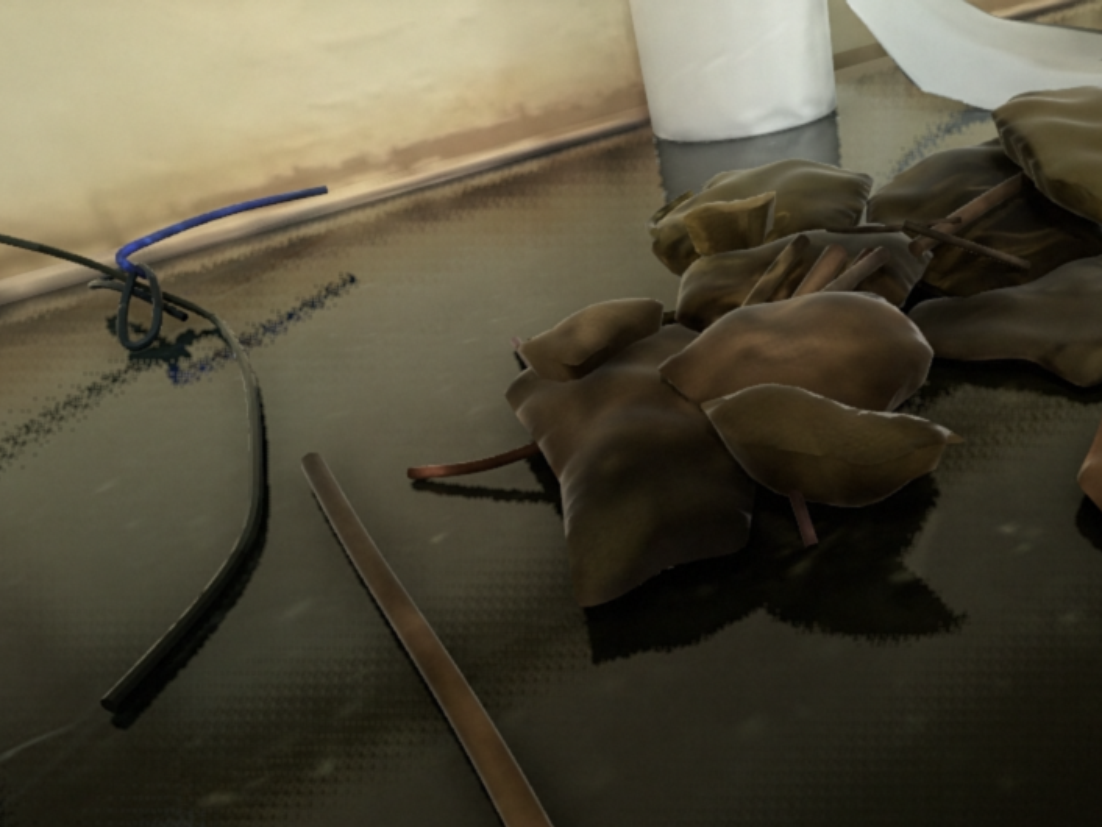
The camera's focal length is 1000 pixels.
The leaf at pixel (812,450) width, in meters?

0.016

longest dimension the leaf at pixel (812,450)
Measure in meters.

0.033

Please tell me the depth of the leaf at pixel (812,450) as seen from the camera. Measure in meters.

0.142

